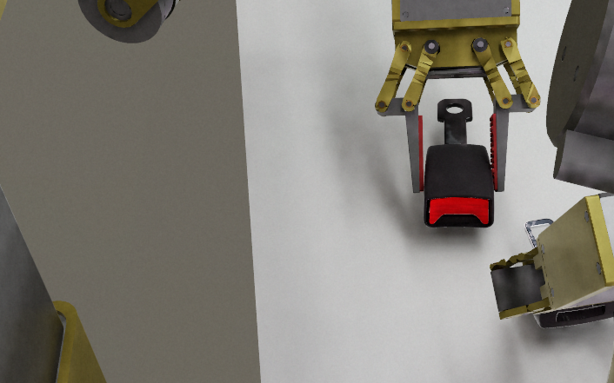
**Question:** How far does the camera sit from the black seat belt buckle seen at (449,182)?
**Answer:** 632mm

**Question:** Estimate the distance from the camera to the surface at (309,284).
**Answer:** 642mm

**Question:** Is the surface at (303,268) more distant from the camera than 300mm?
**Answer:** yes

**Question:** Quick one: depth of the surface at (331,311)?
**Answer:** 620mm

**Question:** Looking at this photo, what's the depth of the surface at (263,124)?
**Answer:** 795mm

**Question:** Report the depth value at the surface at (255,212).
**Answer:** 707mm

